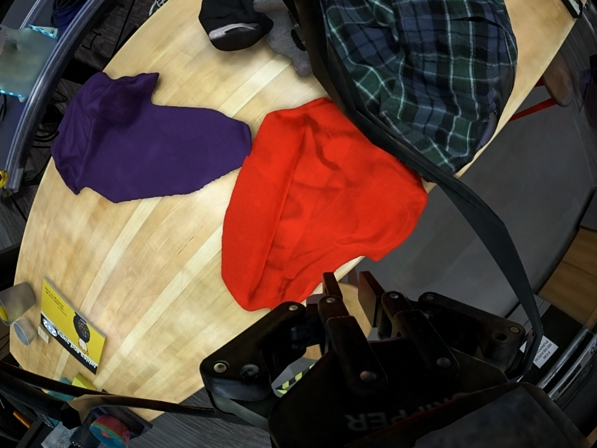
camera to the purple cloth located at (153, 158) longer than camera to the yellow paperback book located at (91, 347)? nope
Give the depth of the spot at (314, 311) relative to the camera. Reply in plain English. Depth: 4.7 inches.
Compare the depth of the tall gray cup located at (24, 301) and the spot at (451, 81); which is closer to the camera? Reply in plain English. The spot at (451, 81) sits closer.
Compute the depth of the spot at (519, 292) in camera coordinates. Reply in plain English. That's 2.4 inches.
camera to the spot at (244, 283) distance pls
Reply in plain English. 16.0 inches, roughly.
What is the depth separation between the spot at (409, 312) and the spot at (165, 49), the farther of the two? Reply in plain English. Depth difference is 8.9 inches.
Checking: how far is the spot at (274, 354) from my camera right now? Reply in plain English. 3.7 inches, roughly.
